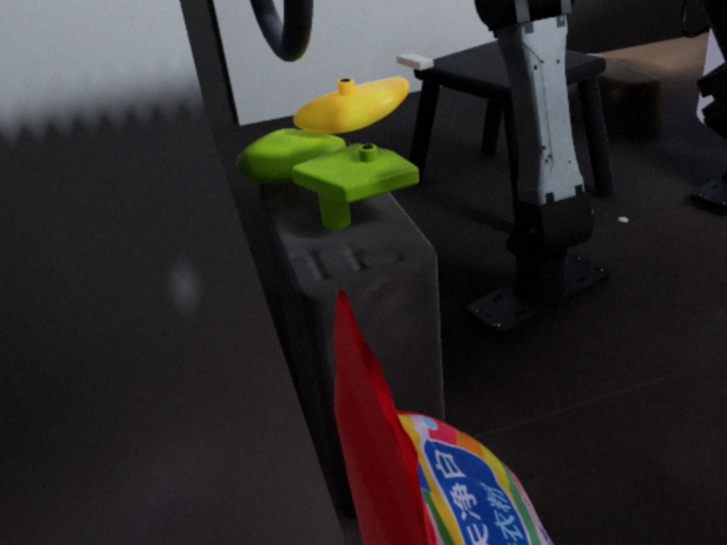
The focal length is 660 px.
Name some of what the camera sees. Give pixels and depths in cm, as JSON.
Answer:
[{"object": "laundry detergent bag", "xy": [418, 532], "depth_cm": 29.3}]

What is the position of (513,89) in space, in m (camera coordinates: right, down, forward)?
(0.169, -0.206, 0.748)

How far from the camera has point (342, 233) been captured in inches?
21.48

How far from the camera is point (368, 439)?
14.90 inches

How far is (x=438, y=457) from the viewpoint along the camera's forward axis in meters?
0.45

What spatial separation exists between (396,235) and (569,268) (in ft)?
1.43

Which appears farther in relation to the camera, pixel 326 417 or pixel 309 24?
pixel 326 417

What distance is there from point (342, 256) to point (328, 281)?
3.6cm

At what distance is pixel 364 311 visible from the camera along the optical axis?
1.635 ft

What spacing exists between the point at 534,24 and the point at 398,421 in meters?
0.53

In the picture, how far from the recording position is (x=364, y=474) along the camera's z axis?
371 mm

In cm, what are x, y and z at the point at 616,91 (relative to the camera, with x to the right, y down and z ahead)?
(47.8, -34.0, 125.2)

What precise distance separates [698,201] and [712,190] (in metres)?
0.03

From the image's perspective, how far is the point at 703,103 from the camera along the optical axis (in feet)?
4.28

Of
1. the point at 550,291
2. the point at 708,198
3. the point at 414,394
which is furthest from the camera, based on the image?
the point at 708,198

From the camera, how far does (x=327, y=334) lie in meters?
0.49

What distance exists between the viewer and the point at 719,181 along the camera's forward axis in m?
1.06

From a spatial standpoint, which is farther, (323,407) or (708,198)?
(708,198)
